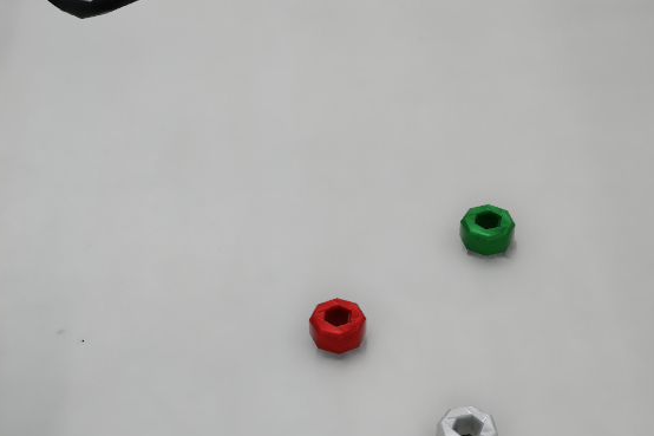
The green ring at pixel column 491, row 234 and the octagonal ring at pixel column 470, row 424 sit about 3 inches from each other.
